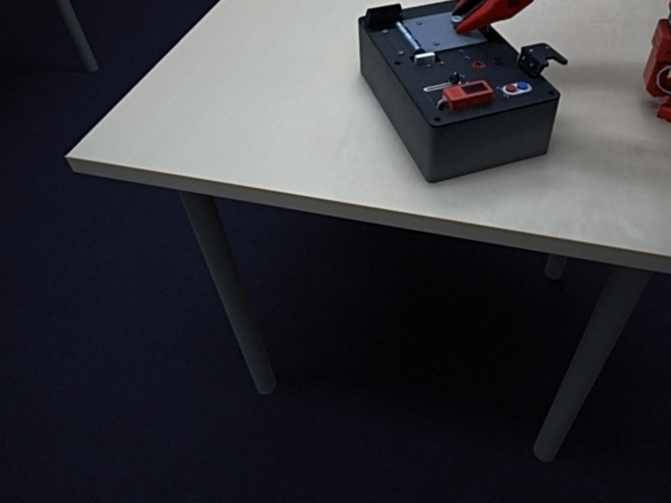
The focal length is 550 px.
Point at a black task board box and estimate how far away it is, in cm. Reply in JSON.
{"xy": [456, 89], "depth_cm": 58.2}
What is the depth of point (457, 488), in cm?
107.7
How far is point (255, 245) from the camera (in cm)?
152.6
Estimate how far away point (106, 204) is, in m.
1.65
